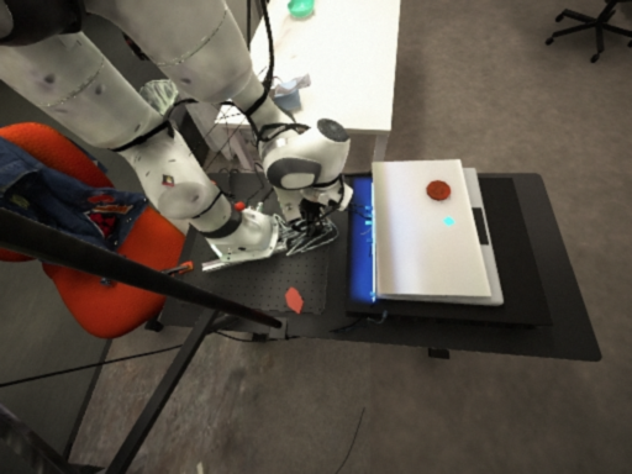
### How far is the spot at pixel (79, 103) from where the picture was taken? Roughly is fine.
I'd estimate 33 cm.

### How far does the camera sit from the spot at pixel (406, 395)? Roughly is fine.
About 126 cm from the camera.

### Give me the depth of the white rectangular panel at (433, 245). Roughly is fine.
It's about 65 cm away.

### So which is further, the coiled grey cable at (296, 241) or the orange disc at (435, 191)?
I think the coiled grey cable.

### Order the spot at pixel (626, 347) and the spot at pixel (562, 290) by distance to the camera: which is closest?
The spot at pixel (562, 290) is nearer the lens.

### From where this photo was taken, how far away is the spot at pixel (105, 412)? Roughly is fine.
137 cm or so.

